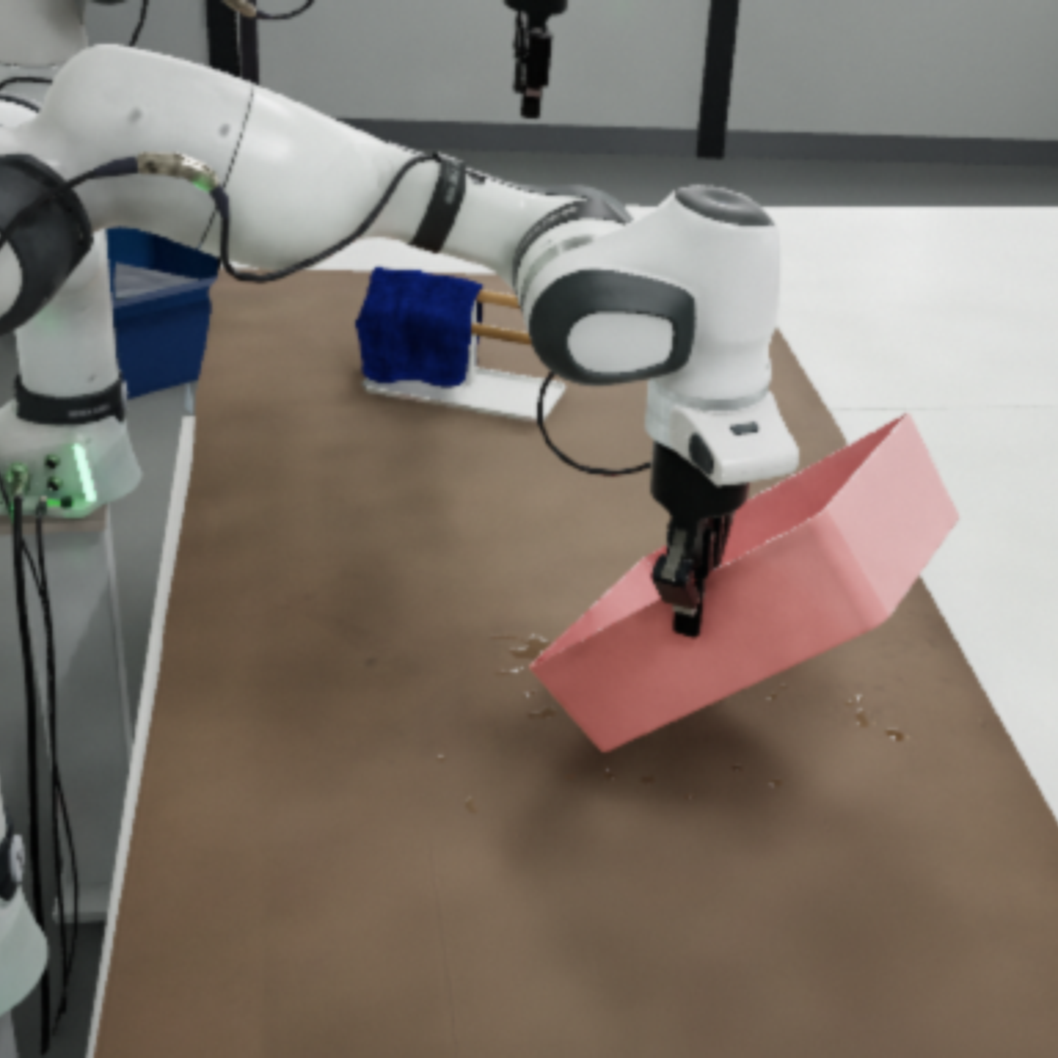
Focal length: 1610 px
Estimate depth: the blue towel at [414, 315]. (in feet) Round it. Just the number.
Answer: 6
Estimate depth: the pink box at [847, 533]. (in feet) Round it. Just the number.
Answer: 4
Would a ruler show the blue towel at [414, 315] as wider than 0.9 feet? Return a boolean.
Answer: False
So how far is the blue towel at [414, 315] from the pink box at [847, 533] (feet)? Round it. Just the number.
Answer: 3
